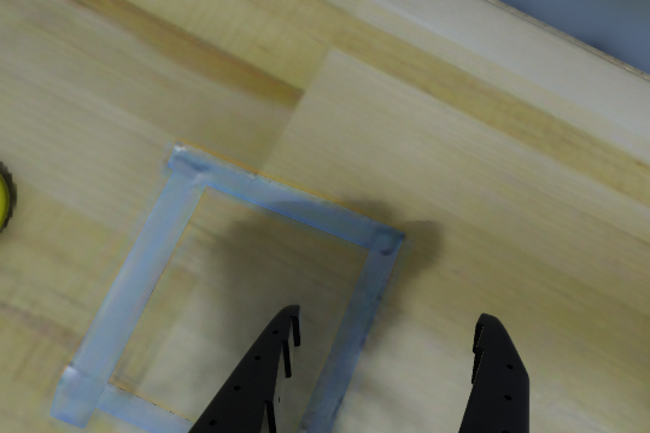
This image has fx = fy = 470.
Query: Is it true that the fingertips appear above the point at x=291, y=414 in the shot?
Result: Yes.
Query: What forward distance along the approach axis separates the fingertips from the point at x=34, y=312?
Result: Roughly 2.7 cm.
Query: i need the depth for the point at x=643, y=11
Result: Roughly 19.3 cm.
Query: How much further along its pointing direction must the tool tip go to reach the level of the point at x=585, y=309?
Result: 4.1 cm along the approach axis.
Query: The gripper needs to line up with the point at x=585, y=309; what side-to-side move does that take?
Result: For the point at x=585, y=309: 10.3 cm right.
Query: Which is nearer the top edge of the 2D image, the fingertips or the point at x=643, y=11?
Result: The point at x=643, y=11 is nearer the top of the 2D image than the fingertips.
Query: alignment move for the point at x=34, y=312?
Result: Adjust 11.9 cm left and 2.7 cm down.
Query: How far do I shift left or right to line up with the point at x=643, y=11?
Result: Around 12.2 cm right.
